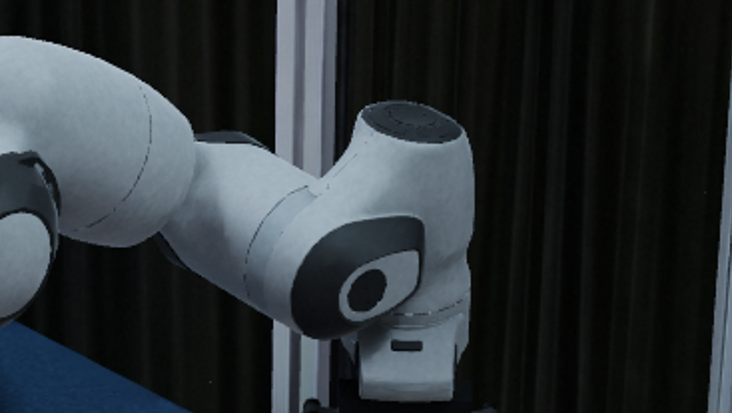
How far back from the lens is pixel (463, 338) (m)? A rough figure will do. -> 3.4m
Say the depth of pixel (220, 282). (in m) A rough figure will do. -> 3.3m
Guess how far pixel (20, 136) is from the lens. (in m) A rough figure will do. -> 3.0m
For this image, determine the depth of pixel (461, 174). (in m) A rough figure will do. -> 3.3m
